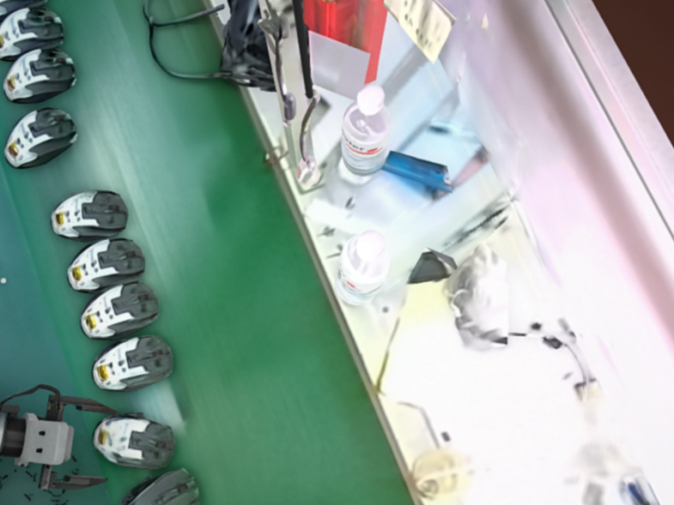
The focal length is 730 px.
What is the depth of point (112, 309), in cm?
103.9
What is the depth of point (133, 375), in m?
1.022
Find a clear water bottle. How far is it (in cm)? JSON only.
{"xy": [364, 138], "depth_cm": 95.8}
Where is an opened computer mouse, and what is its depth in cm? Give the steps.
Position in the image: (118, 433)
Endpoints: (92, 434), (175, 444)
Apparent span = sqrt((175 - 92)**2 + (444 - 434)**2) = 84 px
True span ~ 12.2 cm
Distance = focal length * true span / apparent span = 730 * 12.2 / 84 = 106.0 cm
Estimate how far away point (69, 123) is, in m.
1.125
